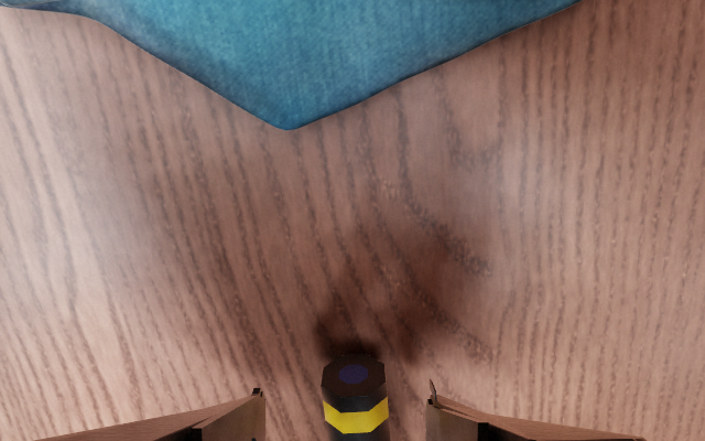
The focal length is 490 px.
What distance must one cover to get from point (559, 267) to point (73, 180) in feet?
0.481

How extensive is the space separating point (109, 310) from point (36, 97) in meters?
0.068

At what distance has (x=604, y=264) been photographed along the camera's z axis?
0.150 metres

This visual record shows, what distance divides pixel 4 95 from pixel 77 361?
8.8cm

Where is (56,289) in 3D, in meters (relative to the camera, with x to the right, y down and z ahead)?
(-0.094, 0.022, 0.156)

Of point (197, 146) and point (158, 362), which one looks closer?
point (197, 146)

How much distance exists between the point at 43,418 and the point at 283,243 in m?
0.114

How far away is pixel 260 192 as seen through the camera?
0.143 meters

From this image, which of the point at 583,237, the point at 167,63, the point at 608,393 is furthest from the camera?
the point at 608,393

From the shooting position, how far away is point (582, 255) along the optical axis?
0.149 metres

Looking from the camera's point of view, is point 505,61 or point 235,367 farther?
point 235,367

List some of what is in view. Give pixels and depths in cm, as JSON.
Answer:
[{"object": "black cylinder", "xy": [354, 402], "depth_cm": 14.6}]

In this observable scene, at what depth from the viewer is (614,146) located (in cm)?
13.7

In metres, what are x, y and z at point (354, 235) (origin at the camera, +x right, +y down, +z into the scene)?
(0.001, 0.004, 0.148)

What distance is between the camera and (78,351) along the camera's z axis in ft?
0.542

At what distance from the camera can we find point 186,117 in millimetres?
136

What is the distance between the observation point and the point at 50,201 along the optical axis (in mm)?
145

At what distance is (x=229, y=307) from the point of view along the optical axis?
15.8 cm
